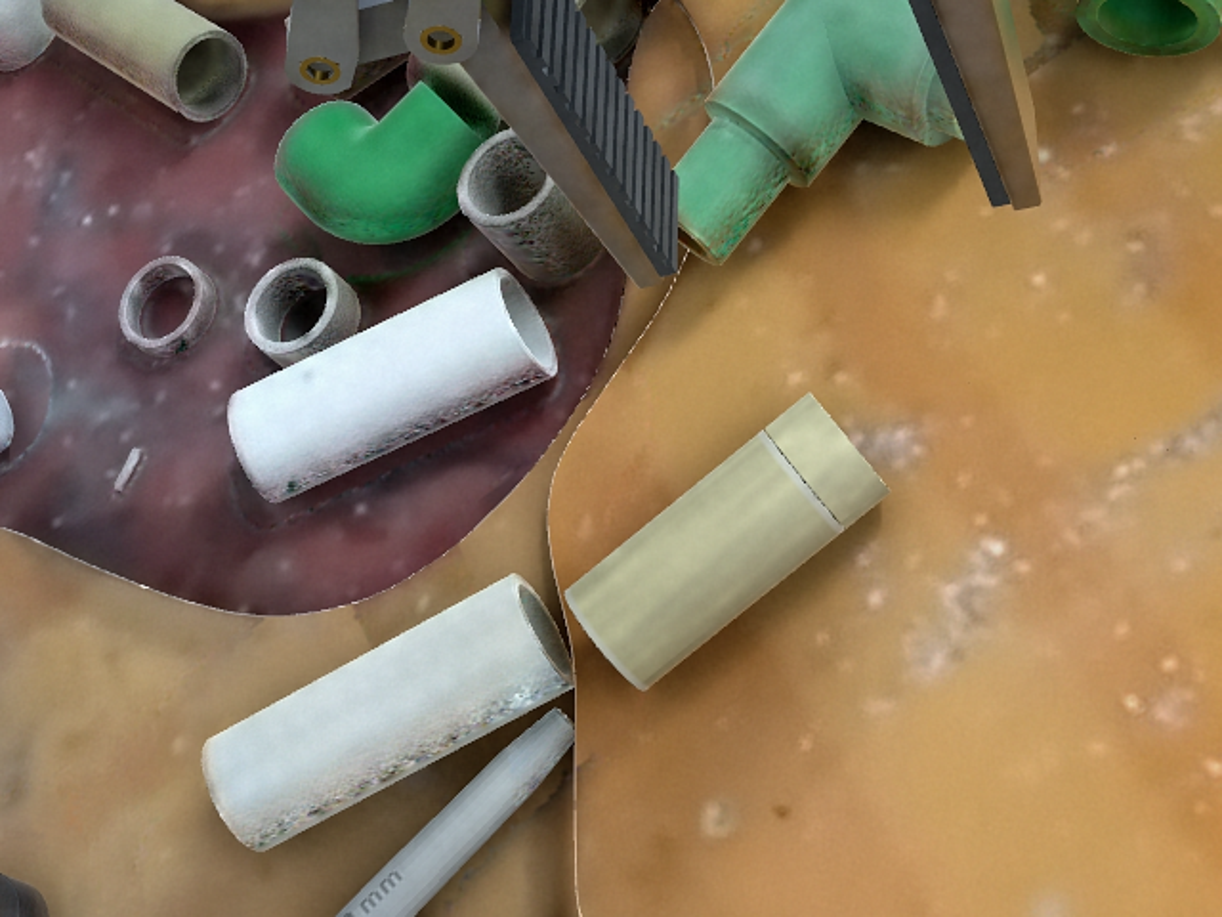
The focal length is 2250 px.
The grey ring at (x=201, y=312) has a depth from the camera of 54 cm.
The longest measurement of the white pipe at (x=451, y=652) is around 8 cm.
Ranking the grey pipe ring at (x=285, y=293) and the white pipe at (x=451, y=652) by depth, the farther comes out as the grey pipe ring.
